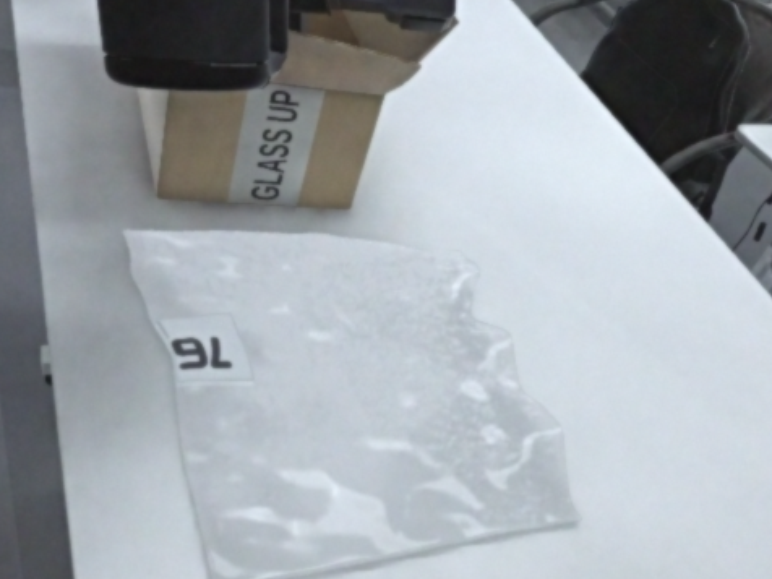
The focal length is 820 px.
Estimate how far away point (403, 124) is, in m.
0.76
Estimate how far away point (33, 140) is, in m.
0.57
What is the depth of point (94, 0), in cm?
73.0
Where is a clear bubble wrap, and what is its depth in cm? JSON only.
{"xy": [320, 430], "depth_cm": 46.2}
